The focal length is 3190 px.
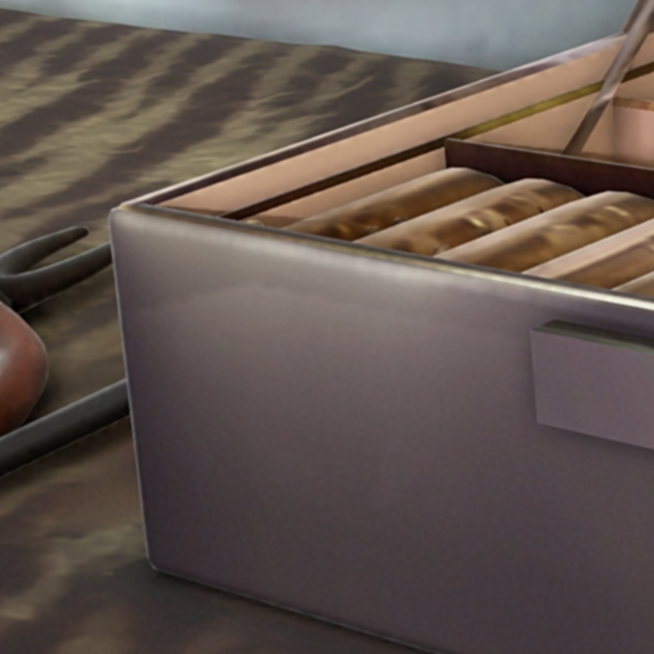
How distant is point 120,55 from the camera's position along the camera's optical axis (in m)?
0.753

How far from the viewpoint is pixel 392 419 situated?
0.415m

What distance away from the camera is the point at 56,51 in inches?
30.03

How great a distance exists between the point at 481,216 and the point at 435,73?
255 mm

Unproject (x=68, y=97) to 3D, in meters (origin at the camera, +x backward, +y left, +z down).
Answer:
(-0.727, 0.059, -0.052)

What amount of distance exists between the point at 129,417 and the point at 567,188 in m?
0.104

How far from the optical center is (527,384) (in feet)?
1.298

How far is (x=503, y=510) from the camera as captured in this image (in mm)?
405

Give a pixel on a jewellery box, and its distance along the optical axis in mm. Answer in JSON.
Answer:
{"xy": [537, 471], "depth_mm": 399}

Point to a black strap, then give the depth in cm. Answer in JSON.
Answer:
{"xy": [30, 444], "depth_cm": 50.8}

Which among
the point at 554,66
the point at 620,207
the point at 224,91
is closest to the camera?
the point at 620,207

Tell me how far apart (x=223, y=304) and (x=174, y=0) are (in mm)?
480

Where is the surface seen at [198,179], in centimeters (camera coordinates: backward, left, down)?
(-45.4, 1.8, -2.1)

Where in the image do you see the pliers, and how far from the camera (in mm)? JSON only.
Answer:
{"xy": [11, 386], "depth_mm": 521}

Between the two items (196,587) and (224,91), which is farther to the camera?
(224,91)

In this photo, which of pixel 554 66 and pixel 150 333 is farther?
pixel 554 66

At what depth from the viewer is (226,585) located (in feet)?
1.473

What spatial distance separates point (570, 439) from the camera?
15.48 inches

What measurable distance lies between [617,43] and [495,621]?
0.440ft

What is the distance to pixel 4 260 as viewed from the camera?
600mm
